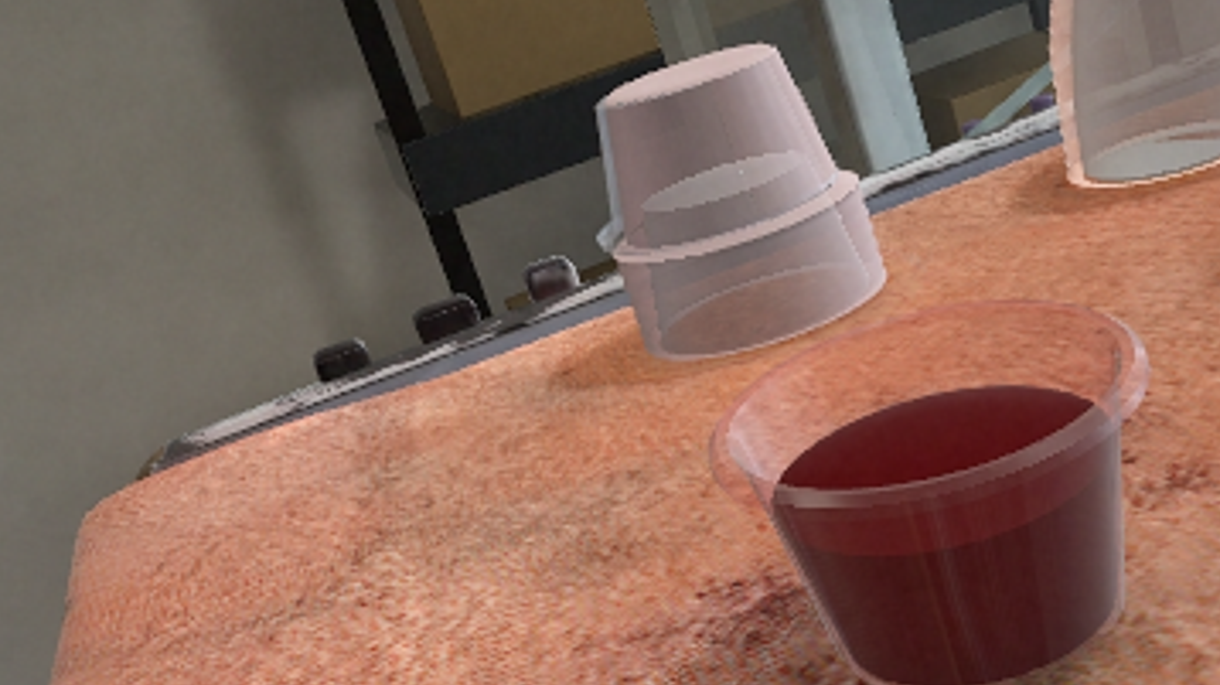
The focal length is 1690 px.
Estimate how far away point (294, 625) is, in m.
0.23
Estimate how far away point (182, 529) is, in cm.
28.5
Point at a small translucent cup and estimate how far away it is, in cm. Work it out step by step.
Location: (656, 161)
Opposite edges: (697, 85), (722, 238)
Span in pixels = sqrt((722 - 697)**2 + (238 - 85)**2) = 155 px
Physical span ~ 2.6 cm
Distance = focal length * physical span / span in pixels = 1690 * 2.6 / 155 = 28.3 cm
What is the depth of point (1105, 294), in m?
0.26
